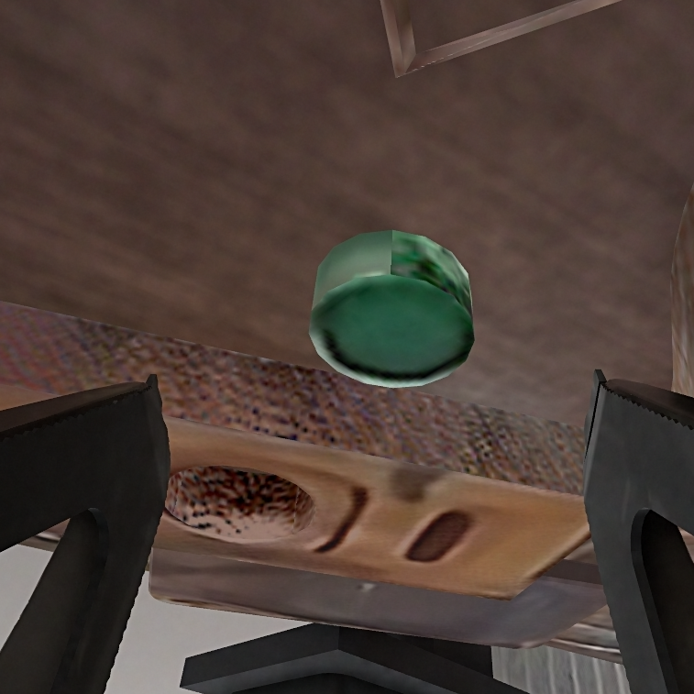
| TCP correction for the surface at [244, 512] | 3 centimetres left, 6 centimetres down |
| in-plane offset from the gripper axis to the surface at [683, 217] | 5 centimetres right, 2 centimetres up |
| tool tip to the green bottle cap at [399, 305] along axis | 3 centimetres |
| end effector to the surface at [244, 512] axial | 5 centimetres |
